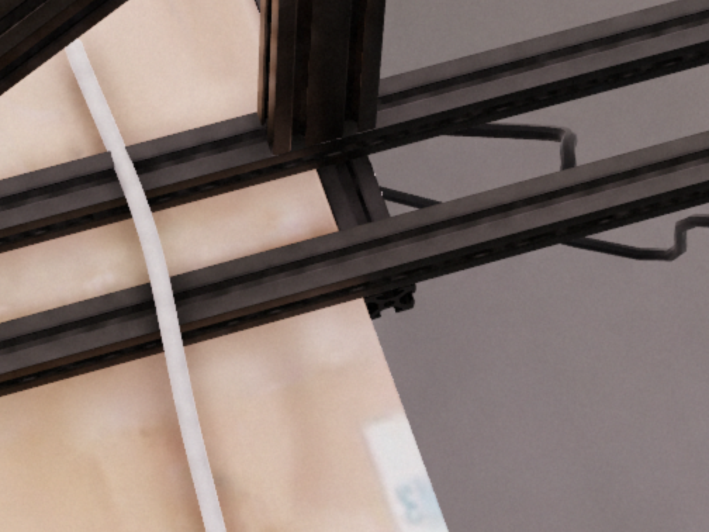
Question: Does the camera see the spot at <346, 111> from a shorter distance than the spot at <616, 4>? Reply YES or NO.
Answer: YES.

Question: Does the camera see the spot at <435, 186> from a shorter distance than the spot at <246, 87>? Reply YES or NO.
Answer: NO.

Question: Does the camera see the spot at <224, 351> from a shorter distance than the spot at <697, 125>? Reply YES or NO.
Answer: YES.

